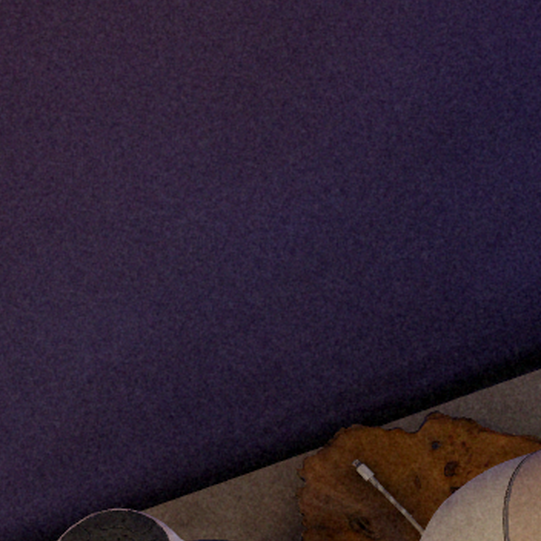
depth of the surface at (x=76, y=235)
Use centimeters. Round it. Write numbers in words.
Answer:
one hundred forty-seven centimetres
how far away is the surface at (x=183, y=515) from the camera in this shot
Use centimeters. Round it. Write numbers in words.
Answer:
one hundred seventy-seven centimetres
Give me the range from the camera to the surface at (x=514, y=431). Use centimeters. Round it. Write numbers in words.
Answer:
one hundred eighty-three centimetres
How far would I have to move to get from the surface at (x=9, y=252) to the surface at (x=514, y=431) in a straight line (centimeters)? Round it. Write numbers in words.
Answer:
fifty-six centimetres
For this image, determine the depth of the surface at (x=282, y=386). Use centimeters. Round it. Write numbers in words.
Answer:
one hundred seventy-five centimetres
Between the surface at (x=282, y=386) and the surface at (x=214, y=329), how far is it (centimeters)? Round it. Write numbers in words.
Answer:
thirteen centimetres
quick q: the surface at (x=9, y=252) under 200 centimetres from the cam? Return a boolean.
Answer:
true
